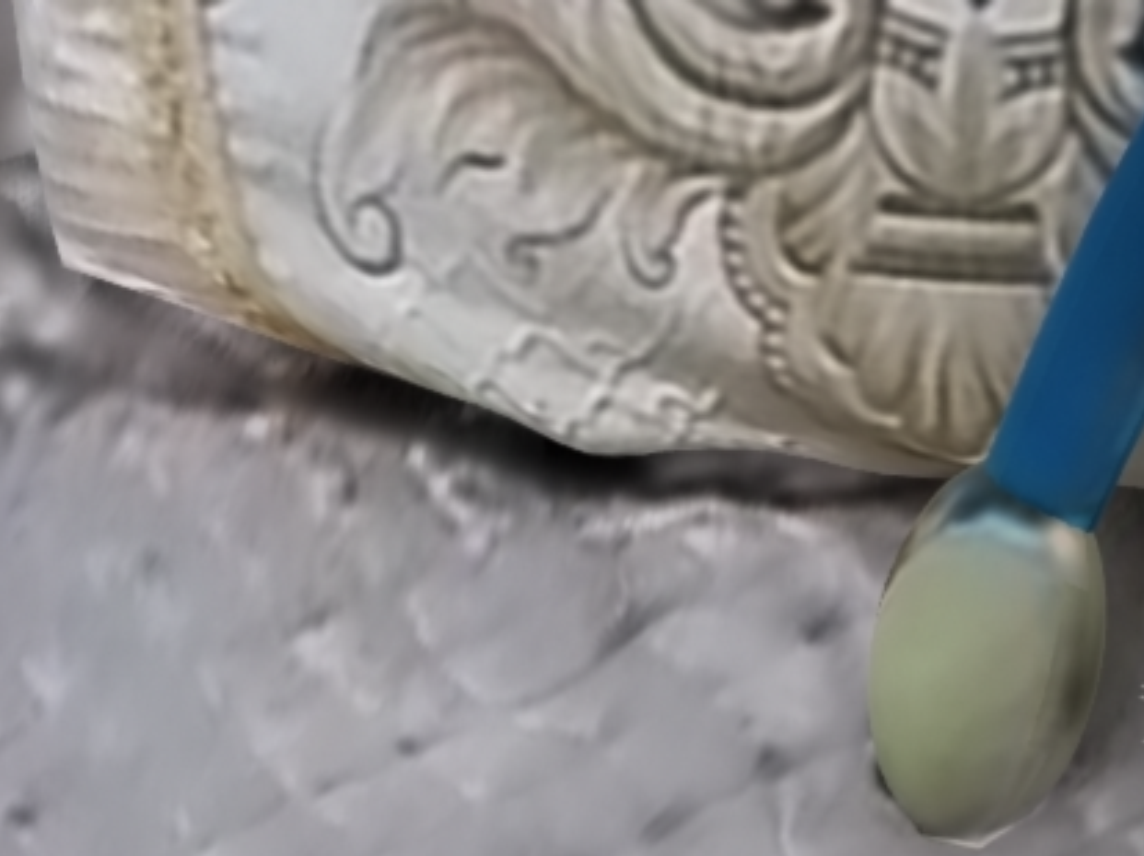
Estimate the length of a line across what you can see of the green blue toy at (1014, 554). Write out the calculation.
Real span: about 19.7 cm
Endpoints: (931, 842), (1141, 121)
Apparent span = sqrt((1141 - 931)^2 + (842 - 121)^2) = 751 px
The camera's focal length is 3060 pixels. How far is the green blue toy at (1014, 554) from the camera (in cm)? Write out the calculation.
Depth = focal length * real span / apparent span = 3060 * 19.7 / 751 = 80.3 cm
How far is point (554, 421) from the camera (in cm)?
90.5
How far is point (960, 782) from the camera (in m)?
0.802
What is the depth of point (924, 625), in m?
0.808
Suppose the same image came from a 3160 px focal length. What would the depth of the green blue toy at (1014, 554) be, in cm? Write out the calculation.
Depth = focal length * real span / apparent span = 3160 * 19.7 / 751 = 82.9 cm
